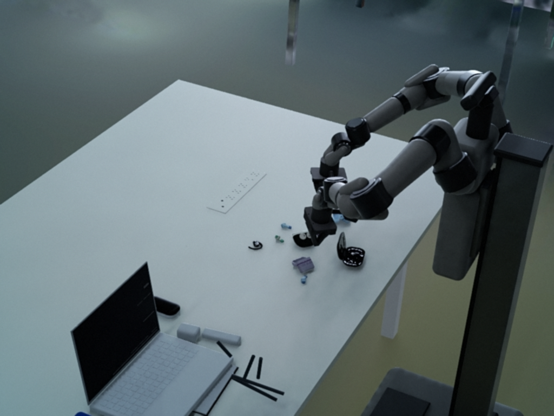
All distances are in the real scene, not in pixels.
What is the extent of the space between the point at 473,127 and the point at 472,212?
22.5 cm

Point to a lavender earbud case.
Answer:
(307, 262)

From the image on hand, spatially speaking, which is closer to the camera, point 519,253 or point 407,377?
point 519,253

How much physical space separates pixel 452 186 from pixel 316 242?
0.501 metres

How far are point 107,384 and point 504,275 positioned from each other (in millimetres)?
1085

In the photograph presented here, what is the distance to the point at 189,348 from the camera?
8.596ft

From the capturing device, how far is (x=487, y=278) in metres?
2.816

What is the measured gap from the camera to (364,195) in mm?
2402

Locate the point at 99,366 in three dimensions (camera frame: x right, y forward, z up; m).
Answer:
(-0.419, 2.453, -0.374)

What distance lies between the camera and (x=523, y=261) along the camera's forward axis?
2.808m

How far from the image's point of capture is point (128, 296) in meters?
2.523

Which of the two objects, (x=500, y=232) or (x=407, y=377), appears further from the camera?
(x=407, y=377)

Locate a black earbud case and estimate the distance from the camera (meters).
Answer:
(351, 258), 3.005 meters

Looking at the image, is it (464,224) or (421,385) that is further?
(421,385)

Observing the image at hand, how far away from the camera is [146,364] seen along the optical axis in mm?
2563

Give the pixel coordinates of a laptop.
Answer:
(111, 325)

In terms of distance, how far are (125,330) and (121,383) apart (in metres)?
0.128

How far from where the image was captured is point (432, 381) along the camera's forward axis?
11.186 ft

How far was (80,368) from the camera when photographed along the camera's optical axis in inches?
94.01

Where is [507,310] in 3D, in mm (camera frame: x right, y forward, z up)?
(628, 2835, -280)
